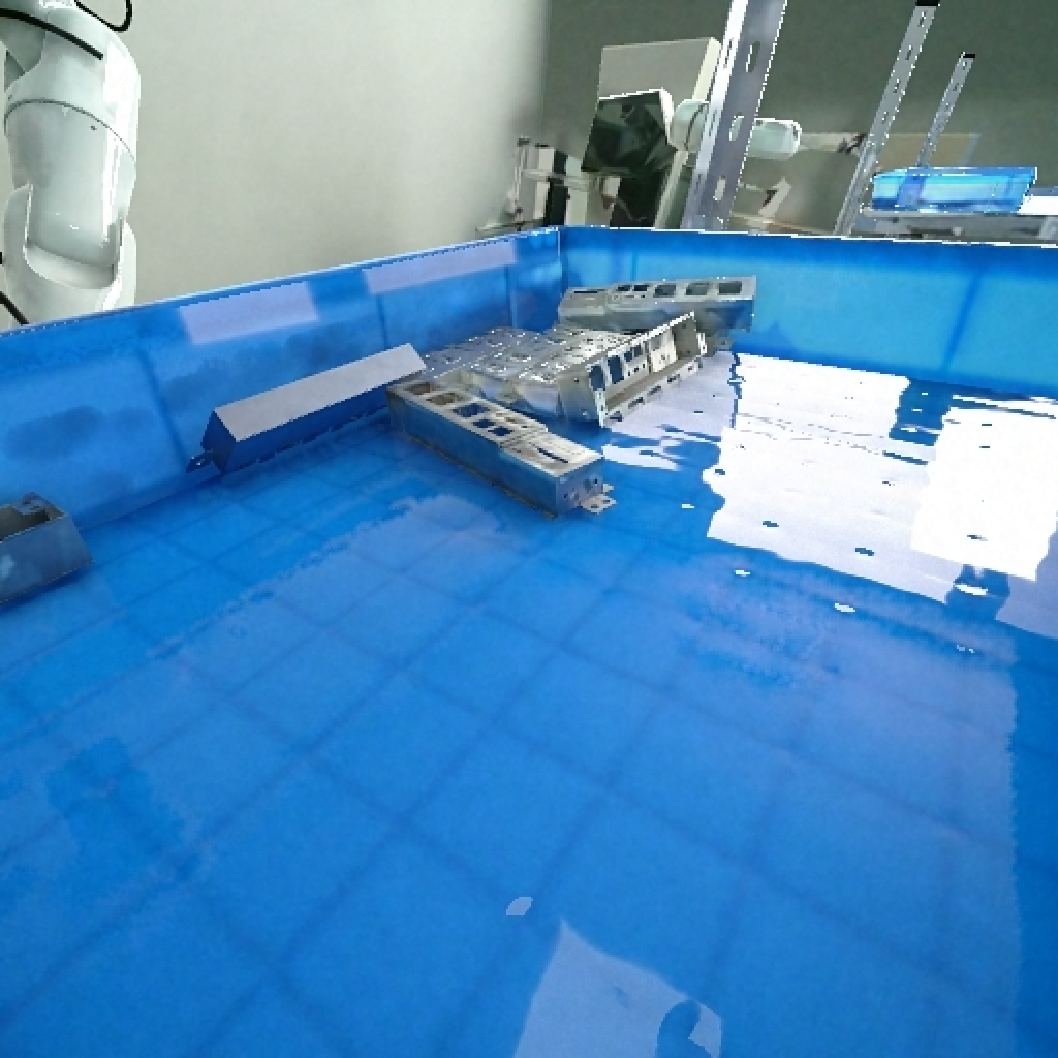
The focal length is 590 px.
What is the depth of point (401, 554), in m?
0.209
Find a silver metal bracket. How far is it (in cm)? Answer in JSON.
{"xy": [242, 447], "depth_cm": 24.8}
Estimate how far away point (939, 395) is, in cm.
33.2
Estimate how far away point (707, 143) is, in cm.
56.1
